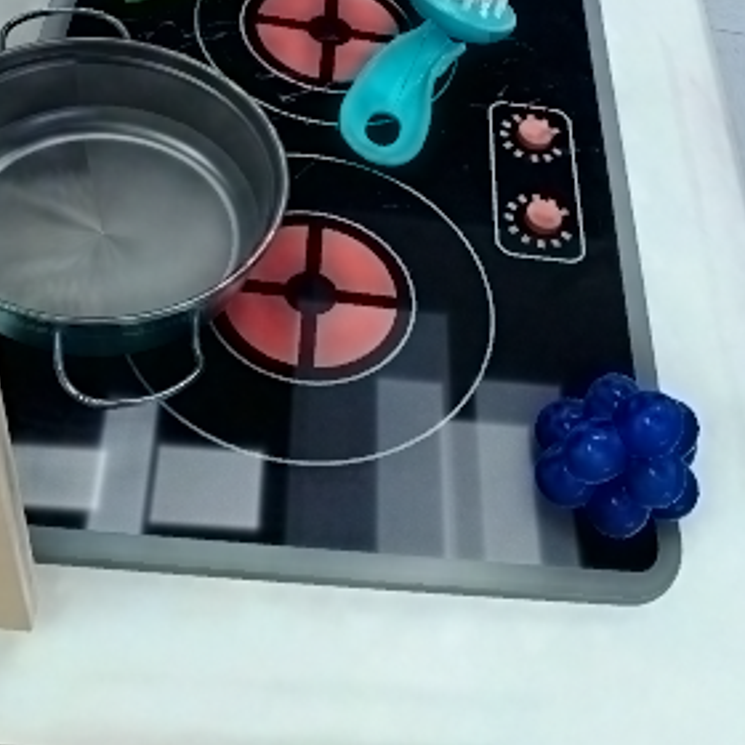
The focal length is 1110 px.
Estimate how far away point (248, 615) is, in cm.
26.3
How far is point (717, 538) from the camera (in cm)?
30.5
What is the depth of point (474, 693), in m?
0.265
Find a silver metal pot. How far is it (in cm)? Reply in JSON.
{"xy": [97, 192], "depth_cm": 32.0}
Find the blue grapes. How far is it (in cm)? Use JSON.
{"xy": [631, 435], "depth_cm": 27.8}
